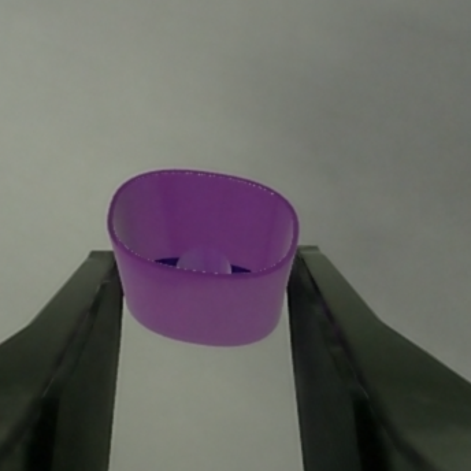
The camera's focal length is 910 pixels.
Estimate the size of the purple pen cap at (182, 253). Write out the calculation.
True span ≈ 2.6 cm
Endpoints: (109, 239), (290, 275)
Apparent span = √((290 − 109)² + (275 − 239)²) = 185 px
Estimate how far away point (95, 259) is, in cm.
14.2
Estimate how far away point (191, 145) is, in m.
0.23
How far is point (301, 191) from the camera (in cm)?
20.8
